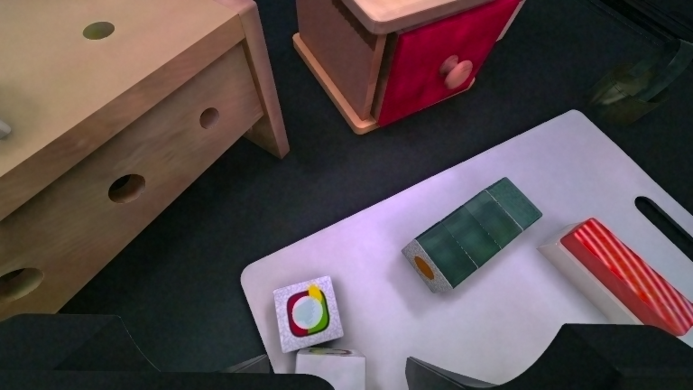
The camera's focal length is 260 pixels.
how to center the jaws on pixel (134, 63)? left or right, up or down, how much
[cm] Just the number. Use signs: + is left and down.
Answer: (+8.1, -14.8)
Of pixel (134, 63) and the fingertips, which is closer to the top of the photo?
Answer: pixel (134, 63)
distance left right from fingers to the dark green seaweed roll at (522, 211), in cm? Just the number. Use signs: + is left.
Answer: -12.7
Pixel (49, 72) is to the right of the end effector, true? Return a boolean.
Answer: false
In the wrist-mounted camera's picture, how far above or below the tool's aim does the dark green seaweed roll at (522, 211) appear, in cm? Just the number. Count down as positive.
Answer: -6.3
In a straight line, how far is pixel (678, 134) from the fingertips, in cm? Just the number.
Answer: 41.7
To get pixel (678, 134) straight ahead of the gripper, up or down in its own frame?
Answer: up
